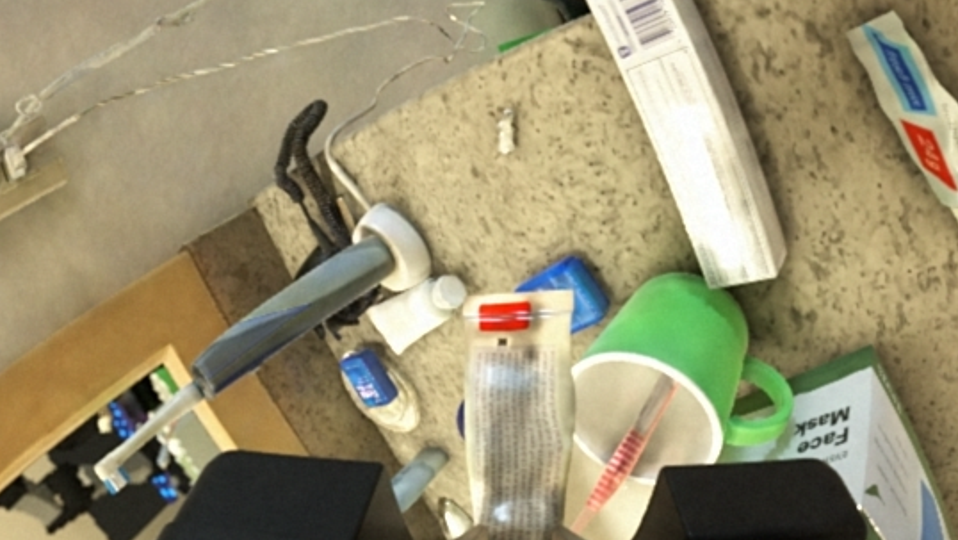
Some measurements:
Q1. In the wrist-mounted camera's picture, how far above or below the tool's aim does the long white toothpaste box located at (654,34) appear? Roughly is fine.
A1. Around 14 centimetres up, I think.

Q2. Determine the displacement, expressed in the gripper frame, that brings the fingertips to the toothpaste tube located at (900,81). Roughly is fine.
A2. You'd move 15 centimetres right, 13 centimetres up and 8 centimetres forward.

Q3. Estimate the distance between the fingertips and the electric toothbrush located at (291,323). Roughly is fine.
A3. 20 centimetres in a straight line.

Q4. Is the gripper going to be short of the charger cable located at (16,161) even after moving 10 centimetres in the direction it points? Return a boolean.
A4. true

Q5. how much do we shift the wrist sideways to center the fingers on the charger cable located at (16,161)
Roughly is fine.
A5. That's 37 centimetres left.

